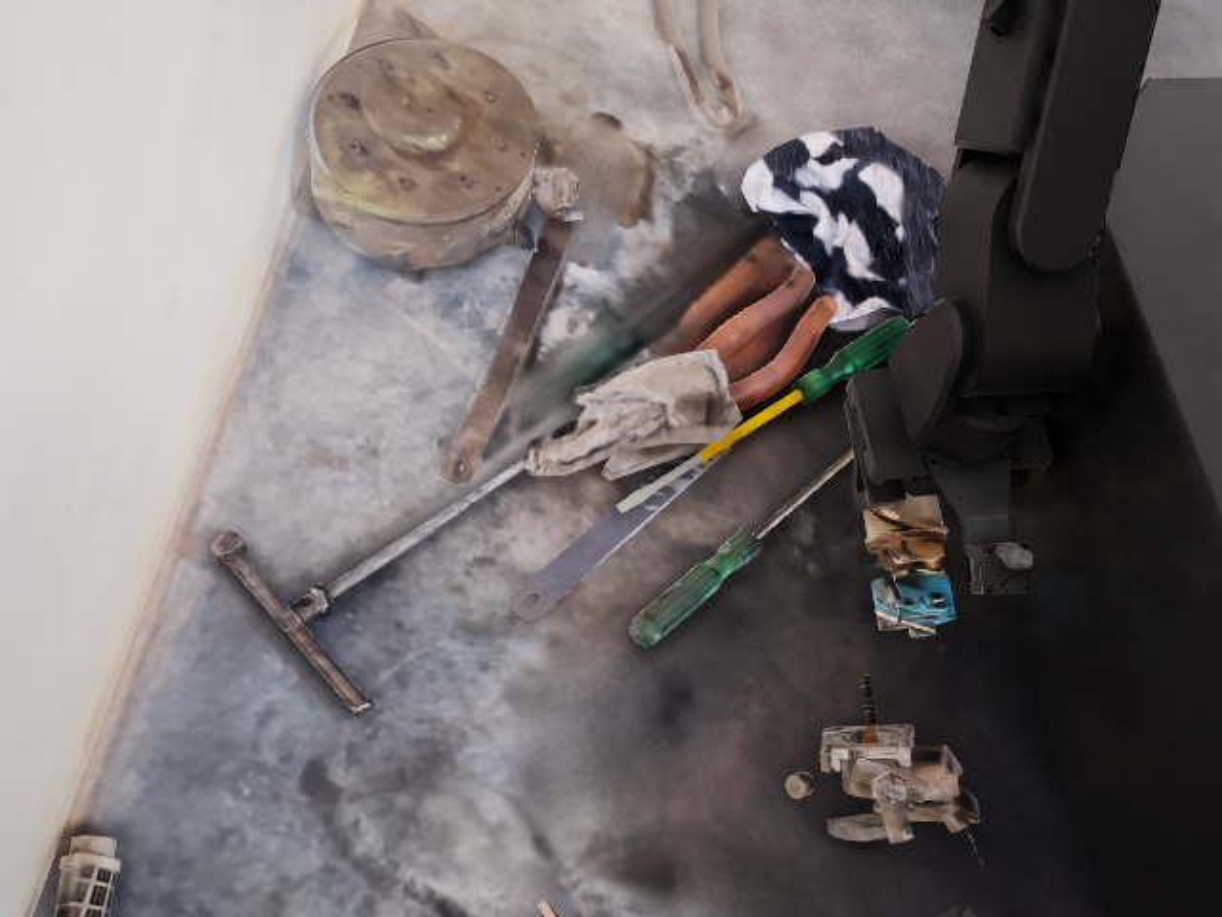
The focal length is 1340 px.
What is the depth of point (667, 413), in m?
0.85
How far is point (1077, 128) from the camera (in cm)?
59.7
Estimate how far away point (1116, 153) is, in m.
0.60
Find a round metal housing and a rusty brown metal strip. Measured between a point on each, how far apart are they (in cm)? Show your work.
Round metal housing: pixel (382, 146), depth ~ 87.5 cm
Rusty brown metal strip: pixel (463, 461), depth ~ 84.6 cm
Offset in the image plane ~ 21.2 cm
Depth offset = 87.5 - 84.6 = 2.9 cm
Total distance = sqrt(offset in the image plane**2 + depth offset**2) = sqrt(21.2**2 + 2.9**2) = 21.4 cm
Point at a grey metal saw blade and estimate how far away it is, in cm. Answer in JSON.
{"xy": [560, 575], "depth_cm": 81.8}
